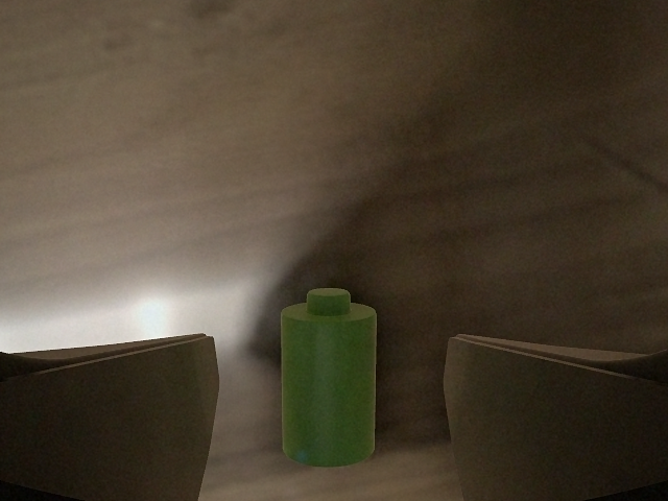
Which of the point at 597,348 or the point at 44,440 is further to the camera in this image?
the point at 597,348

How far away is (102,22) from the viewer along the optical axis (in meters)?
0.13

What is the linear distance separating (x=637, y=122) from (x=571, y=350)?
0.07 metres

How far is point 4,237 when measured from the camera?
0.447ft

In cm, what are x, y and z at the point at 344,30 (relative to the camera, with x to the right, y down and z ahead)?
(0.2, -3.8, 13.1)

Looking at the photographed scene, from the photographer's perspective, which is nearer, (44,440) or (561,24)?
(44,440)

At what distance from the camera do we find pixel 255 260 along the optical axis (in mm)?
137

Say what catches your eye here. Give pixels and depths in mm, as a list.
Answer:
- green marker cap (318, 358): 122 mm

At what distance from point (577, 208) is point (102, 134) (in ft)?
0.28

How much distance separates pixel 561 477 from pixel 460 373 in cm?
4.3

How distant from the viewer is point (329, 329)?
0.399 feet

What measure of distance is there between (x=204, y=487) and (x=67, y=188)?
0.200 feet

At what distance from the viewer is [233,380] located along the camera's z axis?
14.0 centimetres

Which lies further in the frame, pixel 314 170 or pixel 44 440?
pixel 314 170

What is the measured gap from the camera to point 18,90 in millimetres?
132

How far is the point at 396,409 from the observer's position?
0.14 m

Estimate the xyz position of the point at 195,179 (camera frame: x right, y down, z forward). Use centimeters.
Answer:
(-2.5, -1.3, 13.5)

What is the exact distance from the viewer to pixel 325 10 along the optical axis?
131mm
